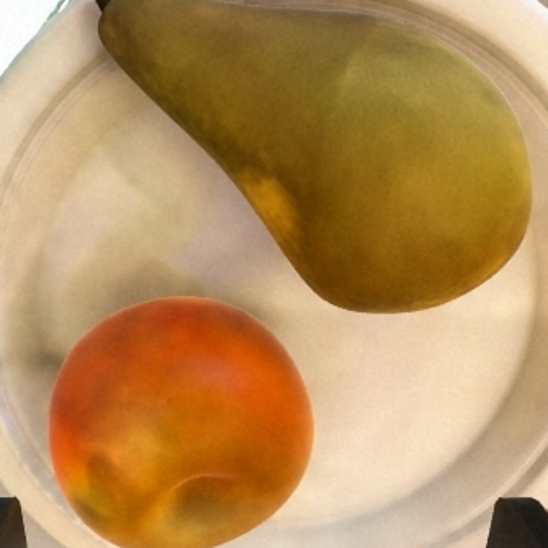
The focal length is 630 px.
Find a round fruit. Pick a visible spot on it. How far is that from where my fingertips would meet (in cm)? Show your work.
Where the fingertips would meet: at (252, 496), depth ≈ 13.0 cm
Round fruit: at (170, 427), depth ≈ 14.6 cm
Forward = object depth - fingertip depth = 14.6 - 13.0 = 1.6 cm
Right of the fingertips ≈ -1.8 cm
Down from the fingertips ≈ -1.2 cm
Straight-line distance = √(forward² + right² + down²) = √(1.6² + (-1.8)² + (-1.2)²) = 2.7 cm
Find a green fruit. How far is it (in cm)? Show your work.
Location: (359, 123)
Edges: (212, 158), (379, 15)
Apparent size = √((379 - 212)² + (158 - 15)²) = 220 px
True size ≈ 4.9 cm
Distance from the camera = focal length × true size / apparent size = 630 × 4.9 / 220 = 14.0 cm
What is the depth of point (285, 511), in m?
0.241
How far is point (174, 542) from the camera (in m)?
0.171
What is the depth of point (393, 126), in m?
0.135
